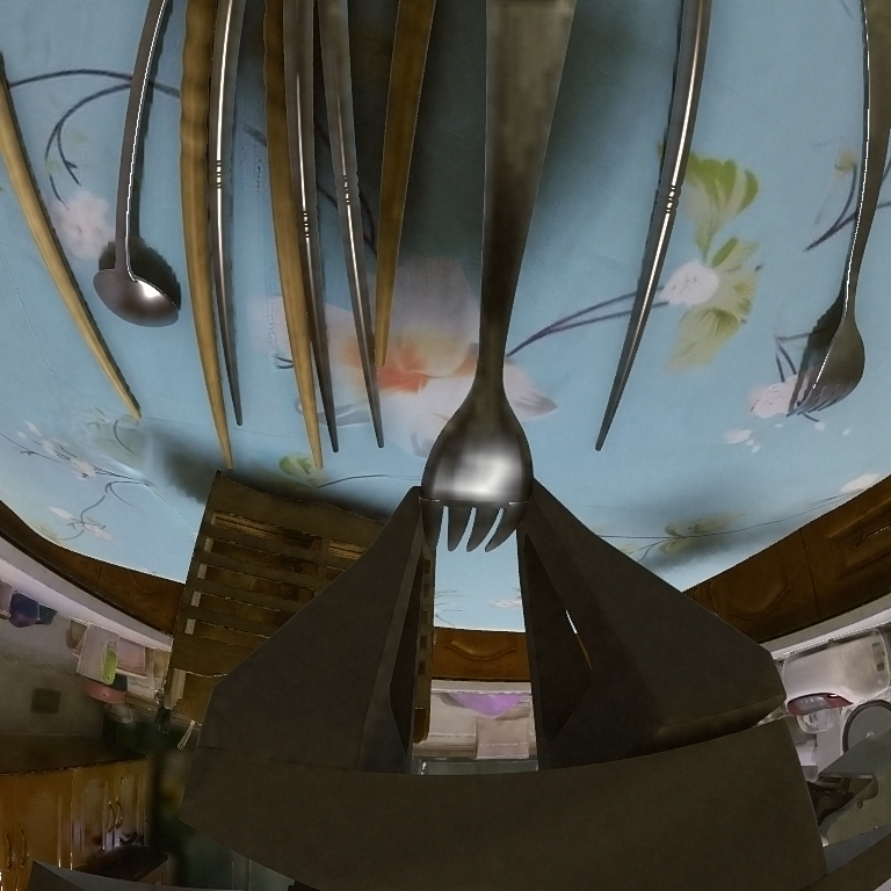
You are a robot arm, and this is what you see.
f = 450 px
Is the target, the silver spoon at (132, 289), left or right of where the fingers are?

left

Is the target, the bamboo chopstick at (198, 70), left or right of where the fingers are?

left

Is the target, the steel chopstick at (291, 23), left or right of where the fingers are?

left

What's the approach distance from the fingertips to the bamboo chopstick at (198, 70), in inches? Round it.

roughly 1 in

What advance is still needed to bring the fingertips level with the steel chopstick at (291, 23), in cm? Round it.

roughly 2 cm

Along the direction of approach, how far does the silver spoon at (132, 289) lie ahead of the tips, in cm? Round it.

roughly 4 cm

